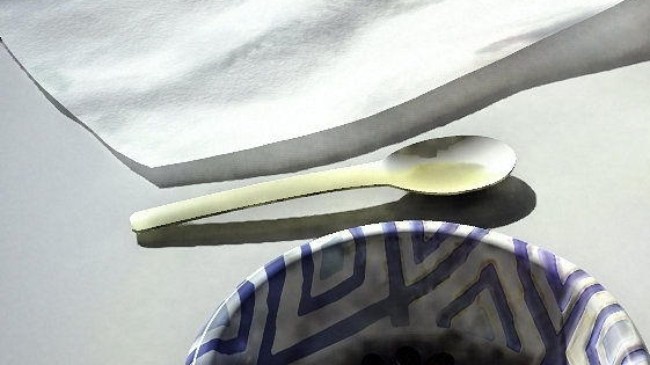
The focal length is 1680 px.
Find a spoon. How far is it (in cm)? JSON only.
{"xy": [450, 173], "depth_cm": 66.4}
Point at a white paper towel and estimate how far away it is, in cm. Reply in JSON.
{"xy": [181, 46], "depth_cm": 72.7}
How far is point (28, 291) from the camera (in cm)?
61.2
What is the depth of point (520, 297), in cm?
57.8
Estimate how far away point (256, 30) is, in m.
0.731
